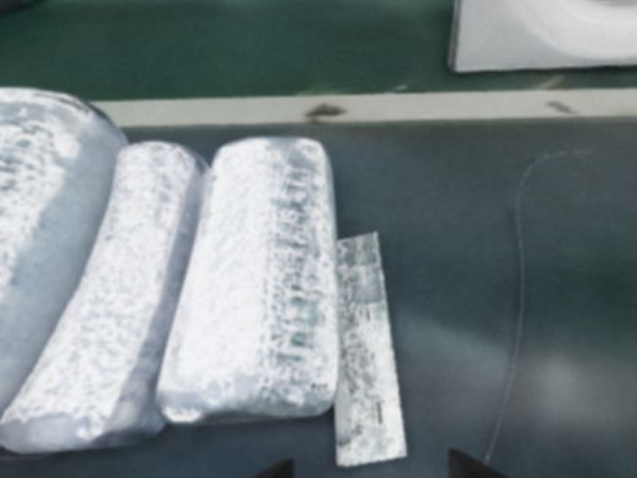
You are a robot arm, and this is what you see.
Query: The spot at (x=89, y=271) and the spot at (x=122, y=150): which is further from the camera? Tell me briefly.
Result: The spot at (x=122, y=150).
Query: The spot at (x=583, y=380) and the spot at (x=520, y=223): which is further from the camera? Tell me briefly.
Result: The spot at (x=520, y=223).
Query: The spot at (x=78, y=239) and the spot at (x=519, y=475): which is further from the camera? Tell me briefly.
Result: The spot at (x=78, y=239).
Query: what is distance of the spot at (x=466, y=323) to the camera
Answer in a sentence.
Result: The spot at (x=466, y=323) sits about 16.0 centimeters away.
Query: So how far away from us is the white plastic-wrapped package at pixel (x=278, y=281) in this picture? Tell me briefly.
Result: About 15.9 centimeters.
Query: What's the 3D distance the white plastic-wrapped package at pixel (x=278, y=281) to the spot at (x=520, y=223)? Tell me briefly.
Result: Somewhere around 16.5 centimeters.
